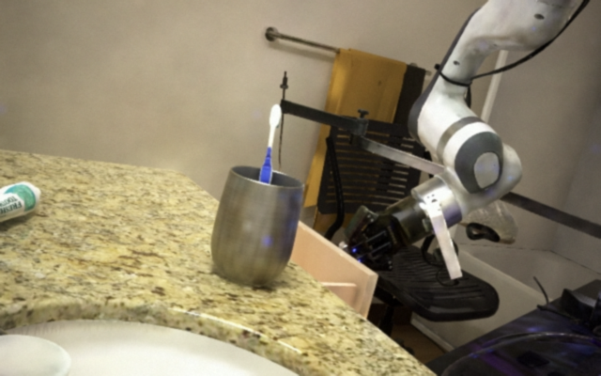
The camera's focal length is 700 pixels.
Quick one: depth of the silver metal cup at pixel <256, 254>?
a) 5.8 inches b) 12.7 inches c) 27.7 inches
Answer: c)
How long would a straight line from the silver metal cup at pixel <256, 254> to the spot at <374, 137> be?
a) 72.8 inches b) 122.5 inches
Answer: a)
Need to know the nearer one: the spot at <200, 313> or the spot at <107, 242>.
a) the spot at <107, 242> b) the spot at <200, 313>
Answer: b)
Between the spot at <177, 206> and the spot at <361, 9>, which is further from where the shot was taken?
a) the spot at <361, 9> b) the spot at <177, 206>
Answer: a)
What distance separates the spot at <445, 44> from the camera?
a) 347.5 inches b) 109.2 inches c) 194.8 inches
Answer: b)
